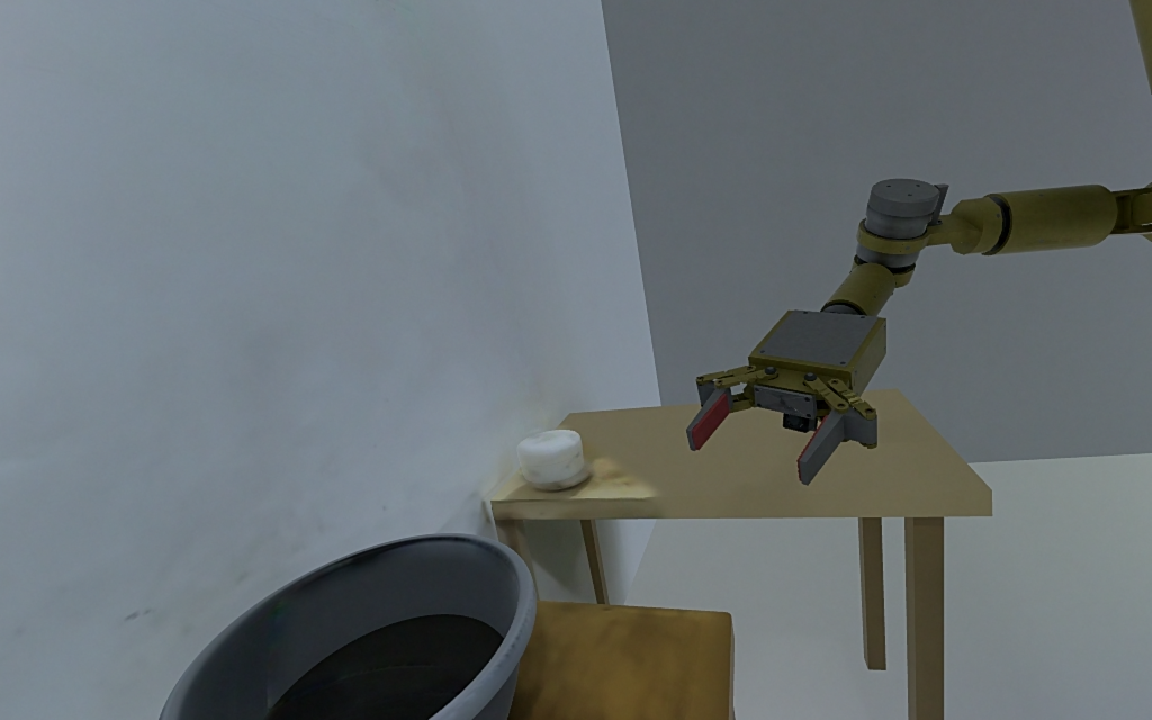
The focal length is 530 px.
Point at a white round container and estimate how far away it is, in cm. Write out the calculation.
Pixel: (536, 462)
Opposite edges: (519, 464), (582, 448)
Apparent size = sqrt((582 - 519)^2 + (464 - 448)^2) = 65 px
Actual size ≈ 12.9 cm
Distance from the camera = focal length * actual size / apparent size = 530 * 12.9 / 65 = 105.2 cm
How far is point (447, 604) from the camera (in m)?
0.616
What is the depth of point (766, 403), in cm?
47.2
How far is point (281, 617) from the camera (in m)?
0.558
